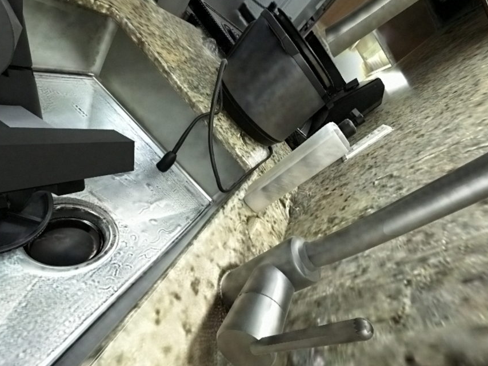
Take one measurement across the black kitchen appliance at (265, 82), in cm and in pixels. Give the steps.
Real span ~ 24.6 cm
Endpoints: (236, 40), (297, 127)
Apparent span = sqrt((297 - 236)**2 + (127 - 40)**2) = 106 px
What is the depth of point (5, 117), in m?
0.119
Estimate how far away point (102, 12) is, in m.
0.350
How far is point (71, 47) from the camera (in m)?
0.361
